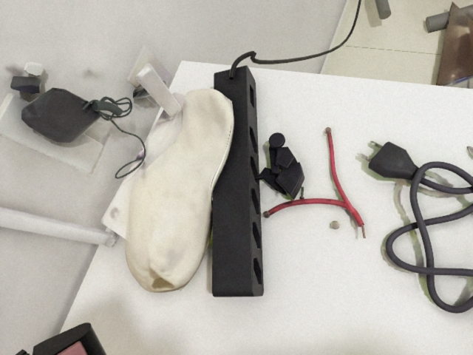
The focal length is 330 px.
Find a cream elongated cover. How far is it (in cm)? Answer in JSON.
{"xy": [168, 249], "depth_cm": 37.0}
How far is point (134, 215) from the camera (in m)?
0.40
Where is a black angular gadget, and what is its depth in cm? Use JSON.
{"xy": [281, 157], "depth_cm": 37.1}
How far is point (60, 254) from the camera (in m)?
0.41
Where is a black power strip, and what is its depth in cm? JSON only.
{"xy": [228, 237], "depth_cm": 34.7}
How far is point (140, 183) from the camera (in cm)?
41.1
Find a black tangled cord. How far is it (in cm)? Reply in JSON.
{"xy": [398, 163], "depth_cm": 33.0}
